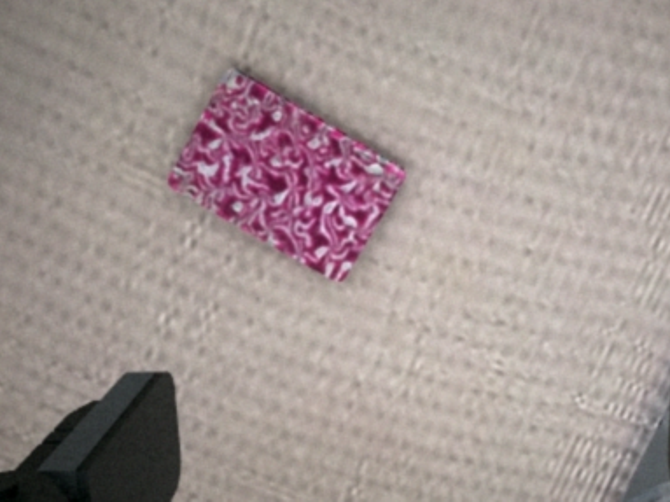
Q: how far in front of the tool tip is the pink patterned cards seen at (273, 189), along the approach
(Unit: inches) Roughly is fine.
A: Around 9 in forward.
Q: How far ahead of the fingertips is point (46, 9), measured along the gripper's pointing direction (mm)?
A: Roughly 226 mm ahead of the tips.
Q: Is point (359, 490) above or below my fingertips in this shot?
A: In the shot, point (359, 490) is below the fingertips.
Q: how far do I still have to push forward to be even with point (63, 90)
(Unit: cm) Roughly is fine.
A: About 23 cm.
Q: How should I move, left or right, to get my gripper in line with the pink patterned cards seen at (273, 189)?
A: It's left for the pink patterned cards seen at (273, 189).
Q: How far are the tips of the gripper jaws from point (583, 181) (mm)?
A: The fingertips are 238 mm from point (583, 181).
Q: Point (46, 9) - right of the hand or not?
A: nope
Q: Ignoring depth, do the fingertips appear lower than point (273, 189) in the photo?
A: Yep.
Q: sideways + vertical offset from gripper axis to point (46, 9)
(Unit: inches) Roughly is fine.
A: The sideways and vertical offset from the gripper's axis to point (46, 9) is 6 in left and 3 in up.
